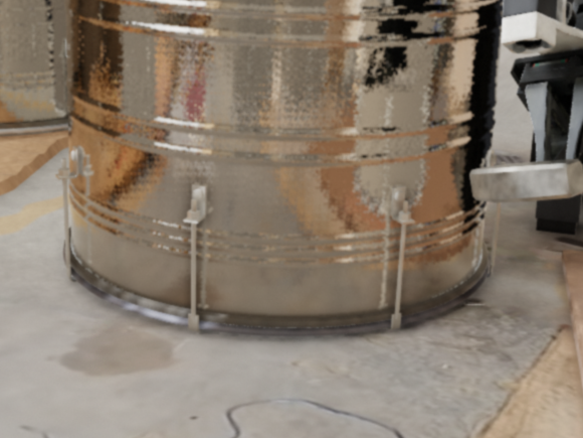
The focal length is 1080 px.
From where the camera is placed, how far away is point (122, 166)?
996 millimetres

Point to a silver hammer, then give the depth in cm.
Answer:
(503,182), 75.6 cm

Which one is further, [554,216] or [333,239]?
[554,216]

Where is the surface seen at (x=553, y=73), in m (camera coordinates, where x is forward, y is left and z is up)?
(0.822, -0.201, 0.112)

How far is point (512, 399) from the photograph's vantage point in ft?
2.907

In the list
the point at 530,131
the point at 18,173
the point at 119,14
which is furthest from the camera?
the point at 530,131

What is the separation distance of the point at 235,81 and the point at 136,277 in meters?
0.223

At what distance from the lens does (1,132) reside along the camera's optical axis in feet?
5.218

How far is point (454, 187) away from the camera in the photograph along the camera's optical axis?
1025 millimetres

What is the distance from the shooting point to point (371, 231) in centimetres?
97.7

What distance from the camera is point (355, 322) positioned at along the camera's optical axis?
993mm

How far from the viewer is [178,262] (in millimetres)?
989

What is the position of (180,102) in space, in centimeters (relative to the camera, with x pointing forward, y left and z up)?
(94.1, 9.7, 10.2)

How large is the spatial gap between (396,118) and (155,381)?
308 millimetres

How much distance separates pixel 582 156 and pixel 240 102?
0.292m

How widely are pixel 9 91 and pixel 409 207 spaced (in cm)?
81.2

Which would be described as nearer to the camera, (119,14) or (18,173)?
(119,14)

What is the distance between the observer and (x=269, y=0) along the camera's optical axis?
2.935 feet
